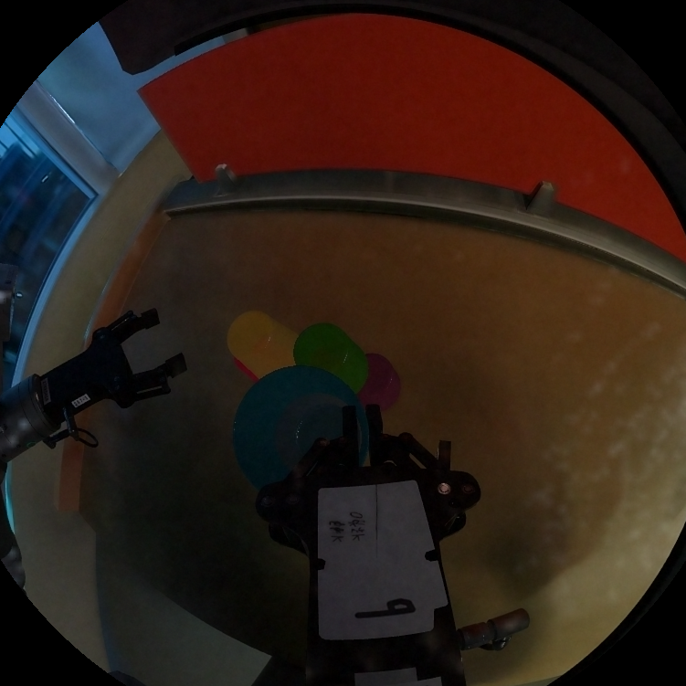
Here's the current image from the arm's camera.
estimated depth of the point at (78, 410)	16.6 cm.
estimated depth of the point at (133, 320)	23.5 cm.
estimated depth of the point at (392, 544)	7.7 cm.
estimated depth of the point at (404, 480)	10.2 cm.
estimated depth of the point at (403, 434)	13.2 cm.
